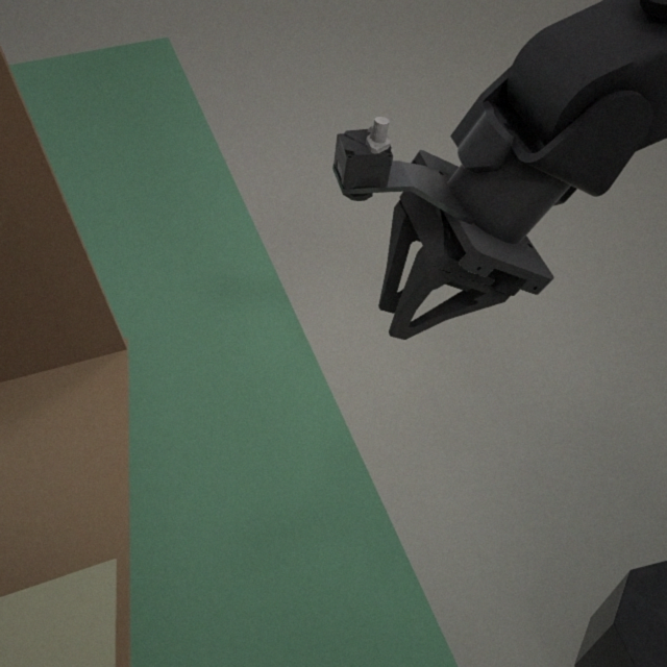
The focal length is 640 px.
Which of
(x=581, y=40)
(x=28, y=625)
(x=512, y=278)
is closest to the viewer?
(x=581, y=40)

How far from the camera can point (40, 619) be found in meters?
0.411

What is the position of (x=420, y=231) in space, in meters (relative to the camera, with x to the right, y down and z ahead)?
(0.052, -0.060, 0.381)

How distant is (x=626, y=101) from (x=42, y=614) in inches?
17.80

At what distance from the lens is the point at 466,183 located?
363mm

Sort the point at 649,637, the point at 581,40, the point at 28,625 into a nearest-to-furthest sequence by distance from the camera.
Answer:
the point at 581,40, the point at 28,625, the point at 649,637

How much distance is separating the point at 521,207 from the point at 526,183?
14 millimetres

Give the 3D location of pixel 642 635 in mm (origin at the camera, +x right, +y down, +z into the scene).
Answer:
(418, 408, 866)

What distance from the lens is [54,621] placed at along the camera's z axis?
1.345 feet

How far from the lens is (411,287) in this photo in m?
0.390

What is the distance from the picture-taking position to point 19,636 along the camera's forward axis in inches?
15.93

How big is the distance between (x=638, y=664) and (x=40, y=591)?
2.540 feet

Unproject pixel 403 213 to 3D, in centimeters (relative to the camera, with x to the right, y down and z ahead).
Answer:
(4.4, -7.5, 39.9)

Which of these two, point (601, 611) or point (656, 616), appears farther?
point (601, 611)

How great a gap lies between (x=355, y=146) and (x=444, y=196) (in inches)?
2.46

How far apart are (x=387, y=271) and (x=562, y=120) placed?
0.151m

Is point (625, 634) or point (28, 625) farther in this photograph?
point (625, 634)

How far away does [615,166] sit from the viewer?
13.16 inches

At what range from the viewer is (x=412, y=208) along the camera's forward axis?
0.394 m

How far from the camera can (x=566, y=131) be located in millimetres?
314

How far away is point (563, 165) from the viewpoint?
326mm

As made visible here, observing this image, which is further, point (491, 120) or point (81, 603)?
point (81, 603)

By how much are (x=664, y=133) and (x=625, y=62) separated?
5.5 centimetres
